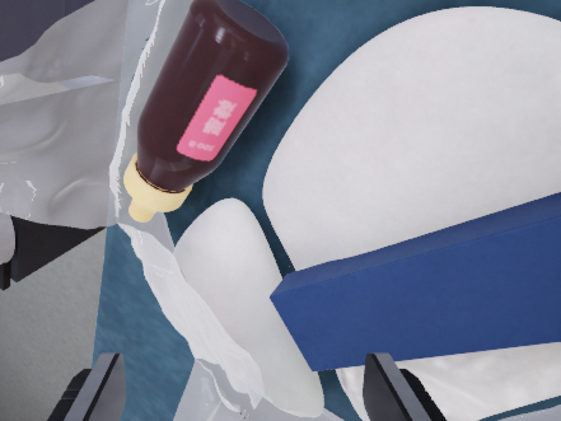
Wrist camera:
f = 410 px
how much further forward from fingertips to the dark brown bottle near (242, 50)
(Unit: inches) 2.6 in.
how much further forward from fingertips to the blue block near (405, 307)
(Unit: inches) 1.5 in.
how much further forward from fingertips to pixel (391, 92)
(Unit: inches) 2.4 in.
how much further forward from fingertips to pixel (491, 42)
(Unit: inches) 1.6 in.
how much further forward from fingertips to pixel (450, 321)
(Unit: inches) 1.2 in.
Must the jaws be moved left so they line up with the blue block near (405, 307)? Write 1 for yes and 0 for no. 0
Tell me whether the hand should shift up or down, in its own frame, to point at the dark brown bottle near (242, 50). Up.
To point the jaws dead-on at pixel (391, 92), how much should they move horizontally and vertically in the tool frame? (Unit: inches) 2.6 in to the right, then 3.9 in up.
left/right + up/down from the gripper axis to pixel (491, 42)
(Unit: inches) 3.9 in to the right, then 4.6 in up.
